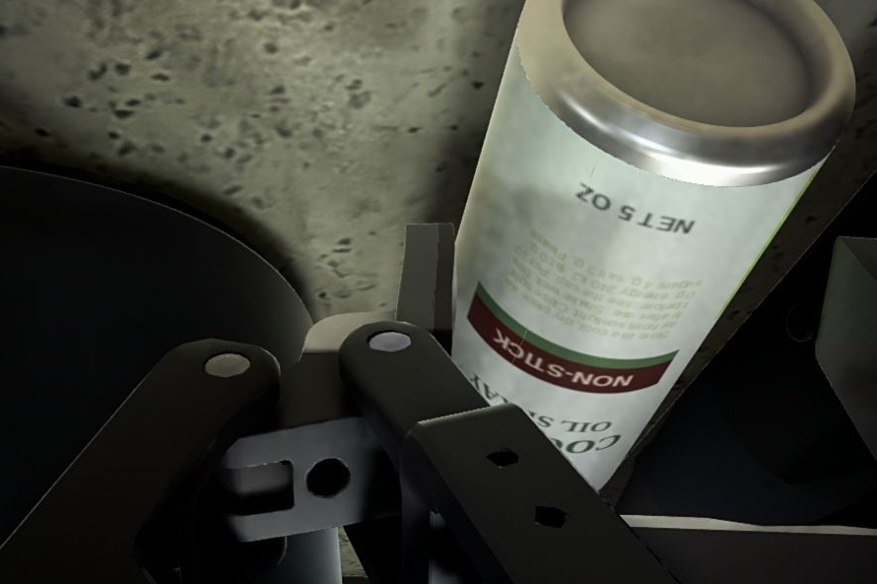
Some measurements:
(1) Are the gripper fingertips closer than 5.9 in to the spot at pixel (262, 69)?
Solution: Yes
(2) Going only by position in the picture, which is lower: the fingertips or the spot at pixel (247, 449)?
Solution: The spot at pixel (247, 449)
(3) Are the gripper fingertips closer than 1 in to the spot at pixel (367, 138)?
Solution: No
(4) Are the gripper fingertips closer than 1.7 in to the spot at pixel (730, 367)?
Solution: No
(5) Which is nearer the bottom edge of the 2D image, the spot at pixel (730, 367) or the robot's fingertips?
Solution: The spot at pixel (730, 367)
